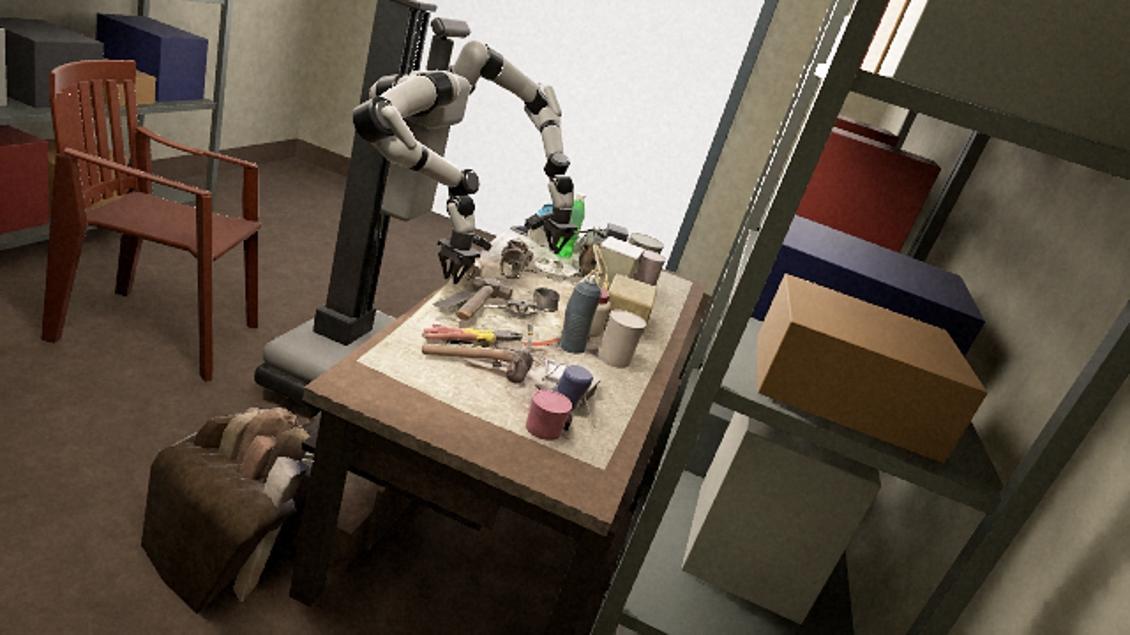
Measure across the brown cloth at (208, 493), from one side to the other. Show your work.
Physical size ~ 33.1 cm
Edge pixels: (152, 463), (278, 531)
Size in pixels = sqrt((278 - 152)**2 + (531 - 463)**2) = 143 px
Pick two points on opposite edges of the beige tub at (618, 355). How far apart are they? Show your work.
Physical size ~ 14.6 cm
Edge pixels: (609, 364), (630, 312)
Size in pixels = sqrt((630 - 609)**2 + (364 - 312)**2) = 56 px
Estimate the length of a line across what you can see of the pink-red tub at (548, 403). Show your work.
Physical size ~ 10.0 cm
Edge pixels: (538, 437), (556, 391)
Size in pixels = sqrt((556 - 538)**2 + (437 - 391)**2) = 49 px
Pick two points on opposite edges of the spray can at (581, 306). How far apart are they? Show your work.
Physical size ~ 20.1 cm
Edge pixels: (568, 352), (590, 277)
Size in pixels = sqrt((590 - 568)**2 + (352 - 277)**2) = 78 px
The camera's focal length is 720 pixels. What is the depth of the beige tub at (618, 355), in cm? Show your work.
Depth = focal length * physical size / size in pixels = 720 * 14.6 / 56 = 187.7 cm
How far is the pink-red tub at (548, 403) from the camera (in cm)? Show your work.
Depth = focal length * physical size / size in pixels = 720 * 10.0 / 49 = 146.9 cm
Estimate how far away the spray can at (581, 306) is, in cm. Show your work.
Depth = focal length * physical size / size in pixels = 720 * 20.1 / 78 = 185.5 cm
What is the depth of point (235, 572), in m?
1.552
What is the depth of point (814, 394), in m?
0.953
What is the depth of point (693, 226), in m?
3.809
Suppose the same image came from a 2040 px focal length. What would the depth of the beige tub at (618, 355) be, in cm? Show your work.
Depth = focal length * physical size / size in pixels = 2040 * 14.6 / 56 = 531.9 cm
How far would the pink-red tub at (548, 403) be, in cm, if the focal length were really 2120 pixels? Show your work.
Depth = focal length * physical size / size in pixels = 2120 * 10.0 / 49 = 432.7 cm
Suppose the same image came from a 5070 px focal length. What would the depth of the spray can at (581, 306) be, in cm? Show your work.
Depth = focal length * physical size / size in pixels = 5070 * 20.1 / 78 = 1306.5 cm
